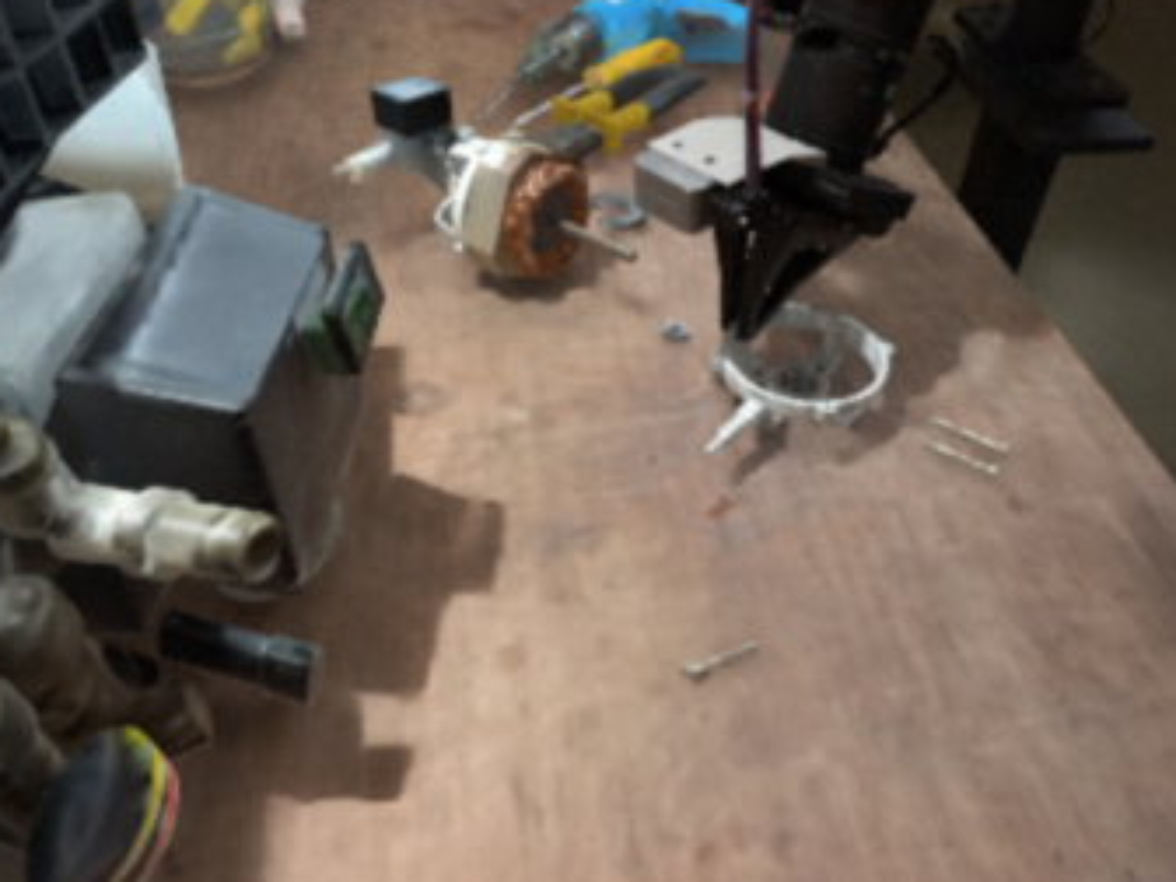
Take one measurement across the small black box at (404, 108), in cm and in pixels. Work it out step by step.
Physical size ~ 4.7 cm
Endpoints: (371, 108), (451, 108)
Apparent size = 451 - 371 = 80 px
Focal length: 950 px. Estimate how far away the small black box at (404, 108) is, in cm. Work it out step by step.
Distance = focal length * physical size / apparent size = 950 * 4.7 / 80 = 55.8 cm
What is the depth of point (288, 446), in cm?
33.4
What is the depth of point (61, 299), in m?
0.321
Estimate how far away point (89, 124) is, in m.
0.544
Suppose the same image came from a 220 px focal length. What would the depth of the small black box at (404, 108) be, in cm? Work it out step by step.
Distance = focal length * physical size / apparent size = 220 * 4.7 / 80 = 12.9 cm
